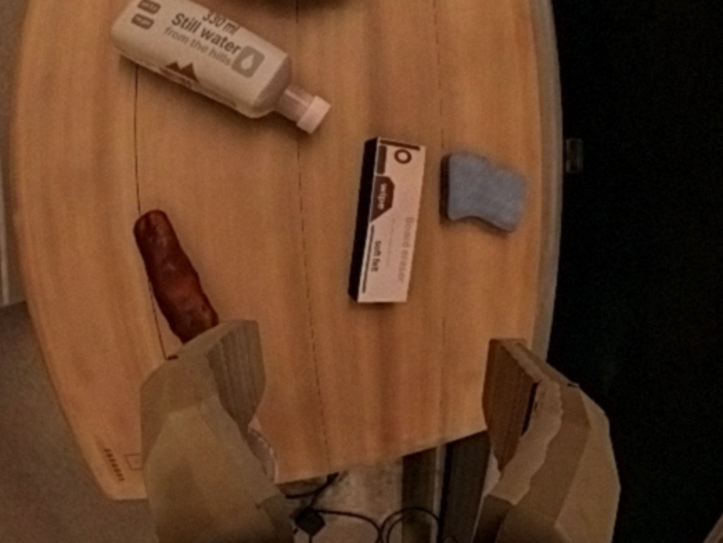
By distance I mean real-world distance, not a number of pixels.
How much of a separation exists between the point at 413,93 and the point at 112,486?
0.572 m

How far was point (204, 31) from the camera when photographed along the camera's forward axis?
231mm

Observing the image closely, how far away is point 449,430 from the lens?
0.456 m

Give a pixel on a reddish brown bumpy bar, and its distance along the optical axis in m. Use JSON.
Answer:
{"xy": [187, 292], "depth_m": 0.292}

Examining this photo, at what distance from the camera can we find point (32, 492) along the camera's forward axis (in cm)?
65.4

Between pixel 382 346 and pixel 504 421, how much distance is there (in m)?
0.298

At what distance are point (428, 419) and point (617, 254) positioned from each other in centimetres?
36.7

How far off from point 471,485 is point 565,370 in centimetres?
31.4

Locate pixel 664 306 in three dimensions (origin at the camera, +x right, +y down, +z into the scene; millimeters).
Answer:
(410, 43, 376)

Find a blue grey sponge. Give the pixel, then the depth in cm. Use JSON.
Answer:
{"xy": [495, 201], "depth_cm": 38.0}

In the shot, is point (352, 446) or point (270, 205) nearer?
point (270, 205)

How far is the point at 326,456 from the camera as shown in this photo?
1.324 ft

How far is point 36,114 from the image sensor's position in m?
0.233

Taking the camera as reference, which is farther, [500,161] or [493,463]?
[493,463]

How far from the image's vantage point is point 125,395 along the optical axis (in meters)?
0.315

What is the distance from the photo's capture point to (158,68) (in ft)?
0.806

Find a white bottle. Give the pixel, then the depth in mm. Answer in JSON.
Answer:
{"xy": [227, 60], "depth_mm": 243}

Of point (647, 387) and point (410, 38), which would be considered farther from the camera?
point (647, 387)

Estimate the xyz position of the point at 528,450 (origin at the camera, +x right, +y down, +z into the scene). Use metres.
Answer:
(0.026, 0.028, 0.049)

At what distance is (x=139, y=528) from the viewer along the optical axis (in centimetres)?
78.9
